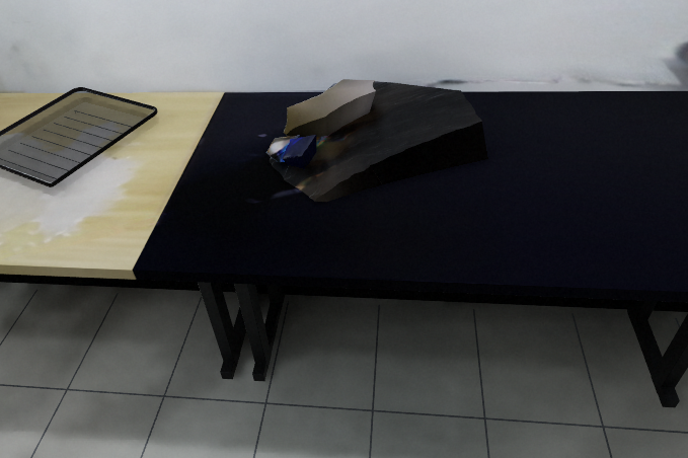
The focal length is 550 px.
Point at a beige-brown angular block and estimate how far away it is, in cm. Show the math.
Location: (338, 108)
Edge pixels: (283, 133), (373, 88)
Size in the image = √((373 − 283)² + (133 − 88)²) = 101 px
True size ≈ 19.5 cm
Distance from the camera = focal length × true size / size in the image = 550 × 19.5 / 101 = 106.2 cm
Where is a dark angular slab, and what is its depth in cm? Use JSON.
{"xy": [445, 123], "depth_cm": 103.5}
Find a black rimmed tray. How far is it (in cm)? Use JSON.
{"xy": [71, 138], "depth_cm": 122.2}
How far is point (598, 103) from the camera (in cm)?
120.8
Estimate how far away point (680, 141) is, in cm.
108.5
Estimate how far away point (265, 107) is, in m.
1.29
